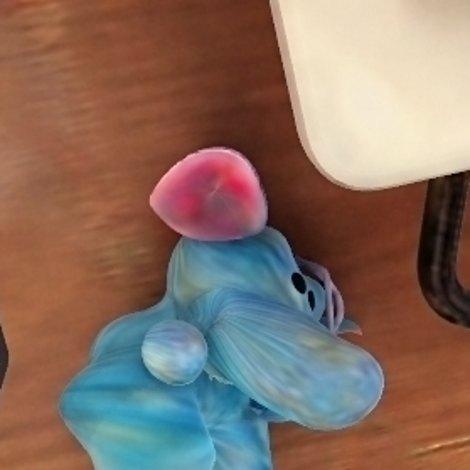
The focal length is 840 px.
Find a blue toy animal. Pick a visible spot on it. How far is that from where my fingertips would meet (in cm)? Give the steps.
Where the fingertips would meet: pixel (336, 319), depth: about 9.3 cm
Blue toy animal: pixel (231, 346), depth: about 17.9 cm
Forward = object depth - fingertip depth = 17.9 - 9.3 = 8.6 cm
Right of the fingertips: about -1.5 cm
Down from the fingertips: about 1.4 cm
Total distance = sqrt(forward^2 + right^2 + down^2) = sqrt(8.6^2 + (-1.5)^2 + 1.4^2) = 8.8 cm
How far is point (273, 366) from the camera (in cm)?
17.6
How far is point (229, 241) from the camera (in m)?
0.190
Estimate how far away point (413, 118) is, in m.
0.107
